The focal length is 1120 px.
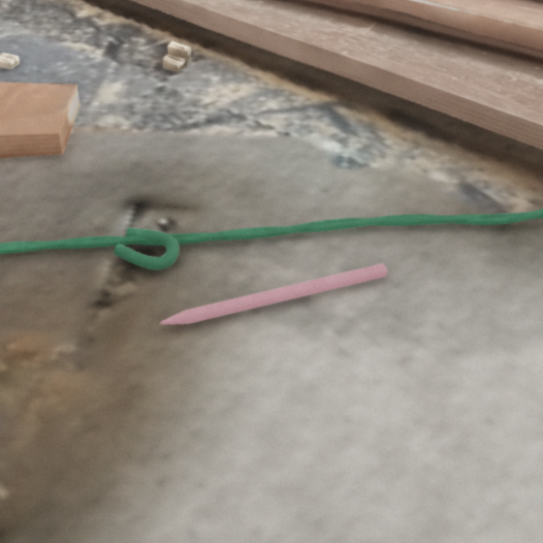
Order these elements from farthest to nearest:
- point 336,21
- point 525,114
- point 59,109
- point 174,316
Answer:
point 336,21 → point 59,109 → point 525,114 → point 174,316

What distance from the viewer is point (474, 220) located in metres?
0.703

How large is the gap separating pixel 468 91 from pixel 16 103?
1.047 ft

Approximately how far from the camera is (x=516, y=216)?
2.294 feet

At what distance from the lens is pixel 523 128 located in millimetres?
743

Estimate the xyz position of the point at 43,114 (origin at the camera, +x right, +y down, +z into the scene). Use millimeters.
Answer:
(-161, -110, 788)

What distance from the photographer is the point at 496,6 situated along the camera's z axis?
2.695 feet

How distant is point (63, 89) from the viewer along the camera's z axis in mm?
816

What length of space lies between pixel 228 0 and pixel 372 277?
347 millimetres

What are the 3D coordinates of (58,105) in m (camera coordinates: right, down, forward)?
(-0.152, -0.119, 0.799)

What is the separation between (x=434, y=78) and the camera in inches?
30.98

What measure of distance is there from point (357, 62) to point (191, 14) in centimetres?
16.6

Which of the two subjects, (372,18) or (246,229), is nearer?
(246,229)

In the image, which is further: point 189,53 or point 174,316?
point 189,53

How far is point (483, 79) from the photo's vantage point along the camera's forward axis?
78.5cm

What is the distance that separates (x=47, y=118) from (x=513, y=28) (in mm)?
336

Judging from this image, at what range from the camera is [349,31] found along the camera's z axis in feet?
2.785
